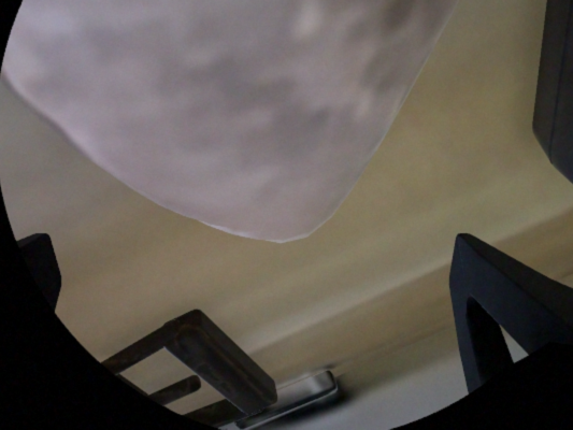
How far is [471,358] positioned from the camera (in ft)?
0.396

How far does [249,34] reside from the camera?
0.099 metres

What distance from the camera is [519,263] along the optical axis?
10.7 centimetres

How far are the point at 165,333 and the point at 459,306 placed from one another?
14.2 cm

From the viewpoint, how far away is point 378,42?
0.345 feet

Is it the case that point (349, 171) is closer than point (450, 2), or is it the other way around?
point (450, 2)

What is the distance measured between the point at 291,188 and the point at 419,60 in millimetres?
41

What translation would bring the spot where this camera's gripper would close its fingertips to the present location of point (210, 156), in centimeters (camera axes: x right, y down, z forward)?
(-0.8, -2.1, -1.3)

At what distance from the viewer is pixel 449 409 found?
0.017 metres

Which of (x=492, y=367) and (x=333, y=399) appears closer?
(x=492, y=367)

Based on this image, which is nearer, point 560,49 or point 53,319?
point 53,319

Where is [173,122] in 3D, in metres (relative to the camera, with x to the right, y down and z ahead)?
(-0.021, -0.017, 0.114)

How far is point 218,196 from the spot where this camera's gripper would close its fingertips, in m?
0.016

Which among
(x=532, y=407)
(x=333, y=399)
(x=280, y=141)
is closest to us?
(x=532, y=407)

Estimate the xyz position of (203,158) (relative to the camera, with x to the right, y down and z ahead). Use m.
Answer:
(-0.017, -0.012, 0.125)

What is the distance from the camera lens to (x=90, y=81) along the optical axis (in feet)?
0.344

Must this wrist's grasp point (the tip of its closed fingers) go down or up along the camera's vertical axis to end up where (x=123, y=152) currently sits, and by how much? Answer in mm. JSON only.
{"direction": "up", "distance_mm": 22}

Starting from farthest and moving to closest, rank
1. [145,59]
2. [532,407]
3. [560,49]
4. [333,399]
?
[333,399], [560,49], [145,59], [532,407]

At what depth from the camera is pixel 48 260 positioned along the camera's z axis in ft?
0.440

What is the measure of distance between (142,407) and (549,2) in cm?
18.6

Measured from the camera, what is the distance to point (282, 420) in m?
0.298

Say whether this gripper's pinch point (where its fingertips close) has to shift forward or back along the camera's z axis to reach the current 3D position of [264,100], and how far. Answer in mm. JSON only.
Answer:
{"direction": "back", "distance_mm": 25}

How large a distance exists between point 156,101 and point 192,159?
1.8 cm

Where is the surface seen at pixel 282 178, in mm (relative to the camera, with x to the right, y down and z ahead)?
(-1, -8, 135)

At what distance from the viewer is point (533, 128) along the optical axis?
0.671 feet

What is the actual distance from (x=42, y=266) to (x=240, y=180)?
46 mm

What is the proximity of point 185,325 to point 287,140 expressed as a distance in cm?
13.7
